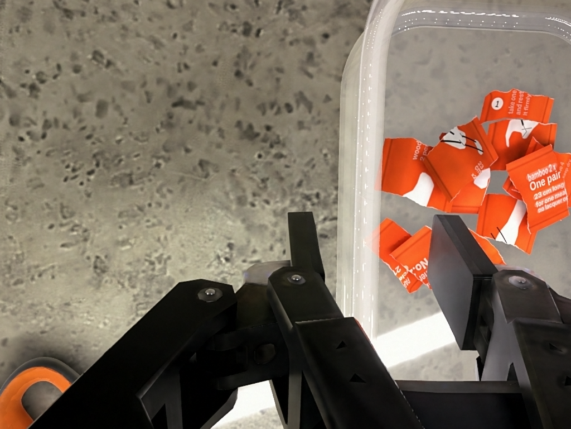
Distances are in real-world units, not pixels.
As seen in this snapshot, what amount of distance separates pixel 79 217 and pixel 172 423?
0.349 ft

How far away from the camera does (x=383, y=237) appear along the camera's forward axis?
0.680 ft

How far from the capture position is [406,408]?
8.4cm

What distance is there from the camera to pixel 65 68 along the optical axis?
18.6 cm

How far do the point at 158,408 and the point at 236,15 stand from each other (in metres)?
0.138

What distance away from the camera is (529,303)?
119 mm

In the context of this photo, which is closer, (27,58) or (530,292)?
(530,292)

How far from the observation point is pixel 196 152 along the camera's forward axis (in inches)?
7.77

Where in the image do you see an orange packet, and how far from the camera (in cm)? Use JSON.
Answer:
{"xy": [444, 165], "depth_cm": 20.1}

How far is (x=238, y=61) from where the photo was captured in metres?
0.196

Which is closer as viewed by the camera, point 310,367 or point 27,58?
point 310,367

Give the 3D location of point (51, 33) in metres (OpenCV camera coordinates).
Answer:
(-0.074, -0.057, 0.184)

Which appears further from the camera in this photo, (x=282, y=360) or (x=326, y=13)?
(x=326, y=13)

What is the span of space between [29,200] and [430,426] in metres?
0.149

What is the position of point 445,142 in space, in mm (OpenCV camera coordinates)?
(55, -25, 201)

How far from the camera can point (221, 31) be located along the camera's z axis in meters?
0.194

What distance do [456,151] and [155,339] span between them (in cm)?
13.5

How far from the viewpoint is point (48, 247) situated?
192mm
